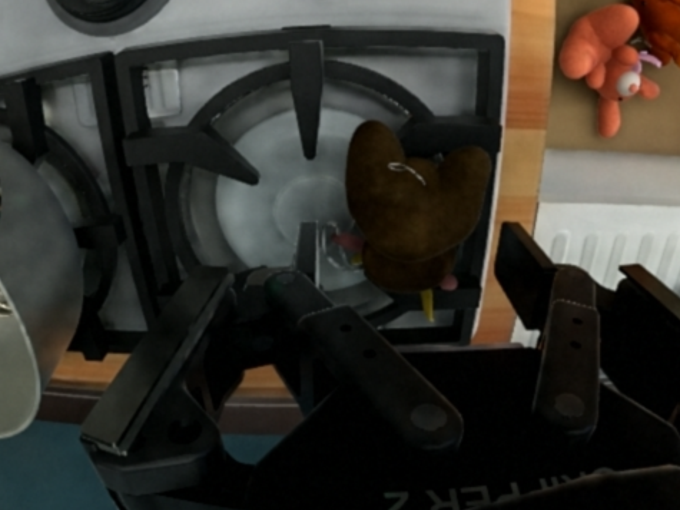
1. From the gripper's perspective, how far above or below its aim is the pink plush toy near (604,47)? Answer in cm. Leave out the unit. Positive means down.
-7.6
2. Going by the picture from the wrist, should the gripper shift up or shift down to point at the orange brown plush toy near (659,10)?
up
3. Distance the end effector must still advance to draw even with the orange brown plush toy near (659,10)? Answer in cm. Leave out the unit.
9.3
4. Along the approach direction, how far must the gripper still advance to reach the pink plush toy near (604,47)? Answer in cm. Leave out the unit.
10.2
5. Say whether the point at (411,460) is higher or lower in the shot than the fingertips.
lower
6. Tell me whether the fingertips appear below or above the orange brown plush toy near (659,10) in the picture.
below
